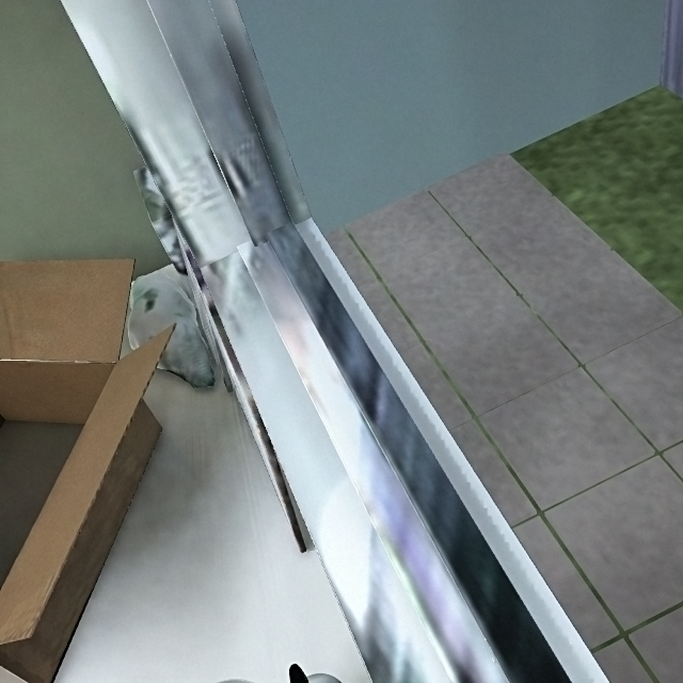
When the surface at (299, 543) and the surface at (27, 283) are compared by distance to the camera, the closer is the surface at (299, 543).
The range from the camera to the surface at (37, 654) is 96.5 centimeters.
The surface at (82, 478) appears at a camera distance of 91.4 centimeters.
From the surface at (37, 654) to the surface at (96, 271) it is 53.1 centimeters.
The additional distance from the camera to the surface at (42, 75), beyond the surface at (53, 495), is 24.2 centimeters.
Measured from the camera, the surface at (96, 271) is 115.9 centimeters away.
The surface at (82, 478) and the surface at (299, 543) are 28.5 centimeters apart.
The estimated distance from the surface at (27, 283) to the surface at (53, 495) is 38.7 centimeters.
